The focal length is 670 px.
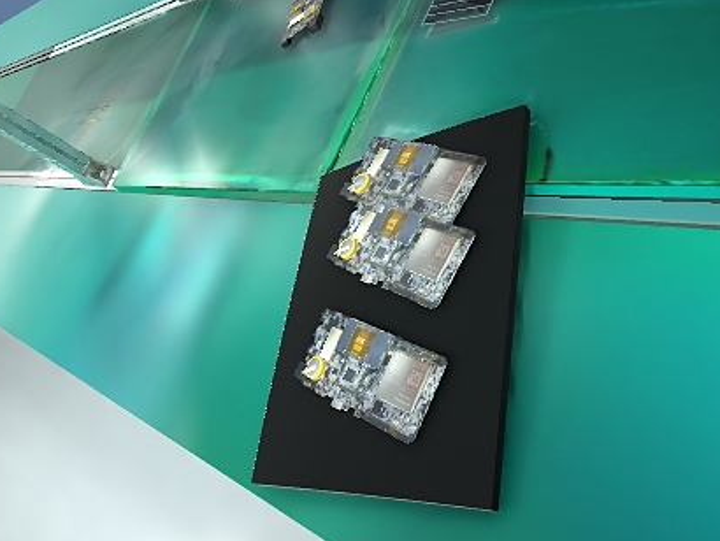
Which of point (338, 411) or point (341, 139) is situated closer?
point (338, 411)

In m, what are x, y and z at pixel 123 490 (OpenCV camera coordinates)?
(-0.752, 0.702, 2.124)

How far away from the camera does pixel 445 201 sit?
0.572 meters

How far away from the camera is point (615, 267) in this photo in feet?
1.577

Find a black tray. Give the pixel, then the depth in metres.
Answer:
(348, 450), 0.539 metres

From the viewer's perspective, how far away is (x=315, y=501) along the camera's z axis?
1.870ft

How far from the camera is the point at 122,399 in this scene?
870 millimetres

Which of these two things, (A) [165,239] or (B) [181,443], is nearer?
(B) [181,443]

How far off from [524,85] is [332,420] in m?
0.337

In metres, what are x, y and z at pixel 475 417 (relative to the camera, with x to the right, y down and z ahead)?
(0.083, 0.106, 0.480)

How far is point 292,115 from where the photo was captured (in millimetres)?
858

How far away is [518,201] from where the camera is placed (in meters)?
0.533

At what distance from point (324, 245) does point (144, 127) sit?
2.171 ft

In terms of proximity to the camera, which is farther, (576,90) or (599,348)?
(576,90)

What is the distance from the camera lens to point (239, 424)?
2.251ft

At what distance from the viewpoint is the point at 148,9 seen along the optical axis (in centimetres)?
158.0

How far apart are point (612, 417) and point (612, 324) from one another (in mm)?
66

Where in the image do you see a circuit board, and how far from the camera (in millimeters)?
[304, 2], 954 millimeters
